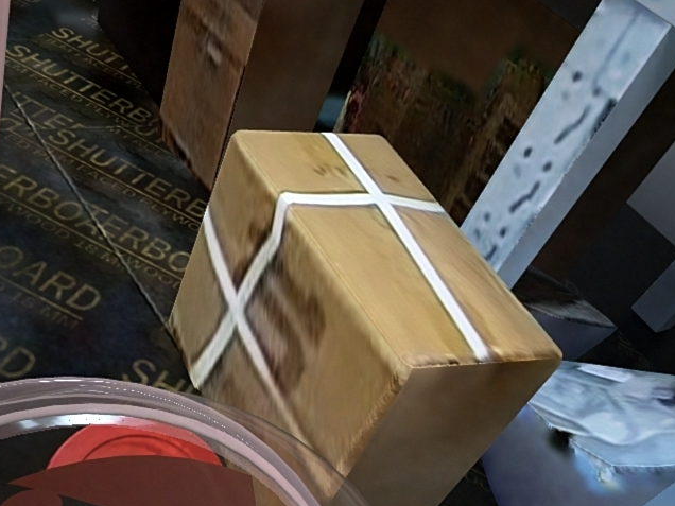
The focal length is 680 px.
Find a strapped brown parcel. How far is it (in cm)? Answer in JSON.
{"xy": [413, 329], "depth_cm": 38.2}
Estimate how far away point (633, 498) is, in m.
0.478
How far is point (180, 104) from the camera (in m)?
0.763
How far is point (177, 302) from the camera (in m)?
0.589
